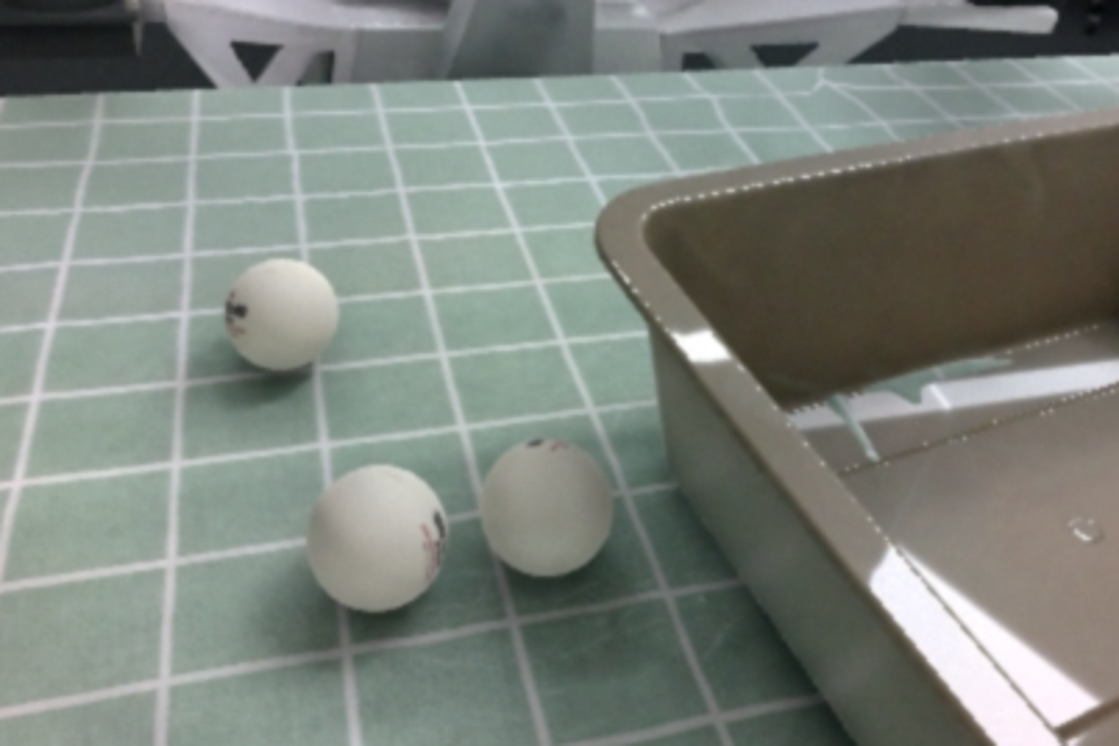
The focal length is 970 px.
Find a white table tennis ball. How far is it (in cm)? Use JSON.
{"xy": [276, 299], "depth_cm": 33.6}
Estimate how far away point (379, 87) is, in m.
0.551
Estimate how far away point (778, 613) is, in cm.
28.2
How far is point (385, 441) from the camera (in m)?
0.336
